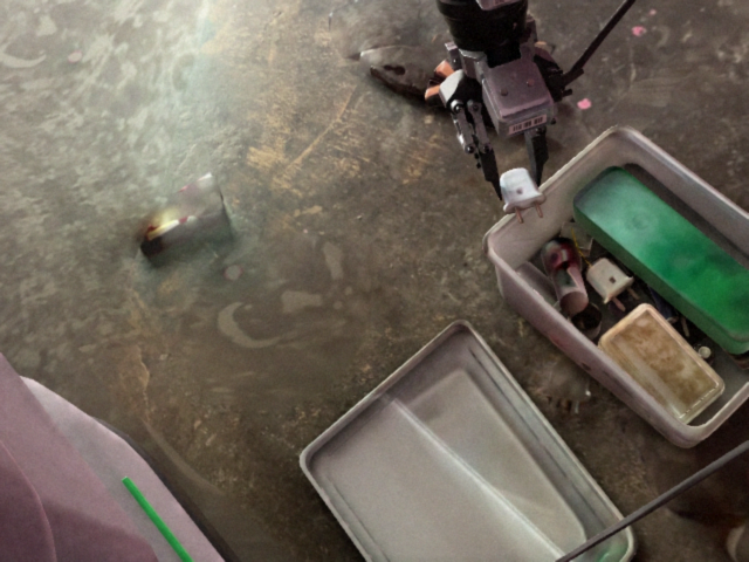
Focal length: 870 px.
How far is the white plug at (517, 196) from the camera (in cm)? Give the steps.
True size ≈ 3.1 cm
Opposite edges: (504, 199), (540, 192)
Apparent size = √((540 - 504)² + (199 - 192)²) = 37 px
Depth = focal length · true size / apparent size = 870 · 3.1 / 37 = 72.9 cm
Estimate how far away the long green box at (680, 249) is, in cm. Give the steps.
True size ≈ 6.6 cm
Opposite edges: (649, 286), (698, 229)
Apparent size = √((698 - 649)² + (286 - 229)²) = 75 px
Depth = focal length · true size / apparent size = 870 · 6.6 / 75 = 76.6 cm
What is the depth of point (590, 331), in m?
0.789
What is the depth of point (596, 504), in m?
0.739
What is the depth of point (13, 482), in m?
0.170
